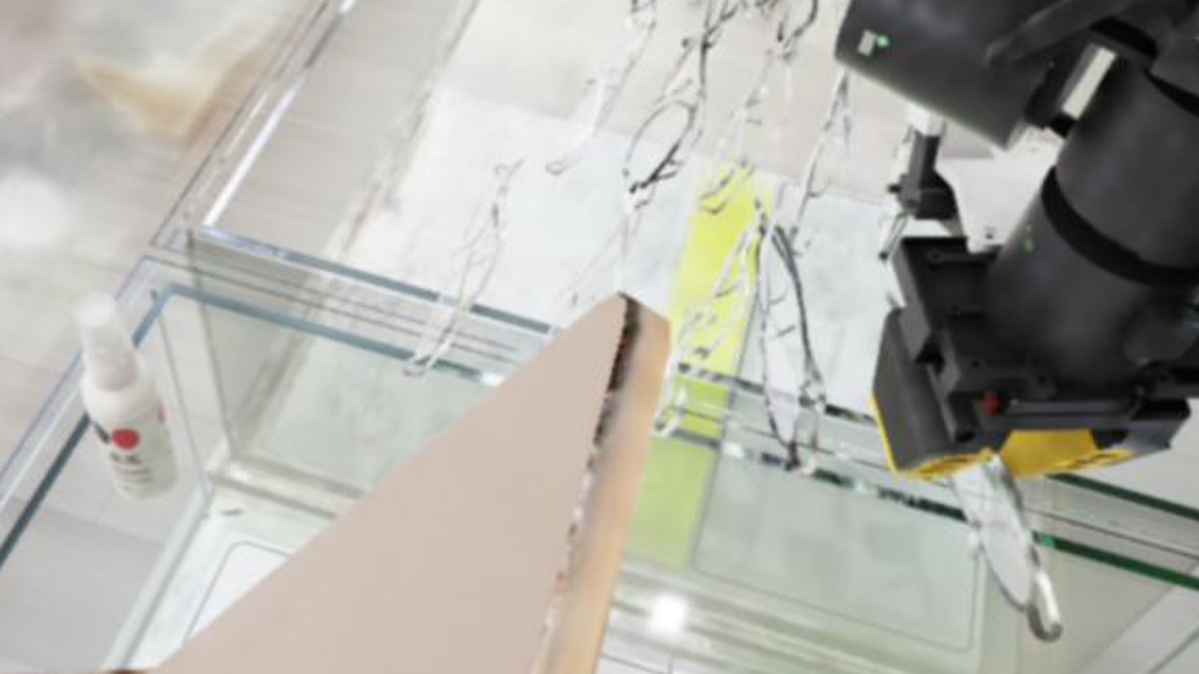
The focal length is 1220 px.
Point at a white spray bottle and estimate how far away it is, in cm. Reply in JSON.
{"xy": [125, 428], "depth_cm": 48.0}
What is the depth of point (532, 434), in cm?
25.1
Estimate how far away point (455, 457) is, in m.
0.28
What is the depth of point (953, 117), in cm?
36.2
